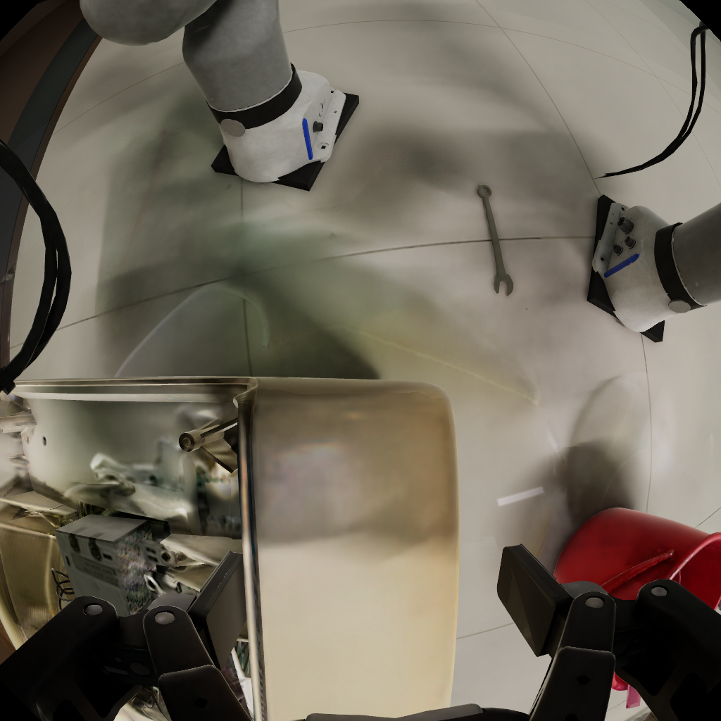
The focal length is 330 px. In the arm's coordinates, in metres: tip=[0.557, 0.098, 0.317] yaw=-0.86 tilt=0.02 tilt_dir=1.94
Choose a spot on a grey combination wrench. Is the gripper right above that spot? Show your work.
Grey combination wrench: at (500, 274)
Where the gripper would land: (370, 438)
Error right in the picture ≈ 0.177 m
Error up in the picture ≈ 0.209 m
Picture right, in the arm's axes = (cos(yaw), sin(yaw)) = (cos(-0.86), sin(-0.86)) = (0.652, -0.758)
Picture up, in the arm's axes = (-sin(yaw), cos(yaw)) = (0.758, 0.652)
Move = error right × picture right + error up × picture up = 0.177 × (0.652, -0.758) + 0.209 × (0.758, 0.652) = (0.274, 0.002) m
New position = tip + move = (0.557, 0.098) + (0.274, 0.002) = (0.831, 0.100) m
Length of the move = √(0.274² + 0.002²) = 0.274 m
Lined up (within 0.02 m)? 0.274 ≥ 0.02, so no
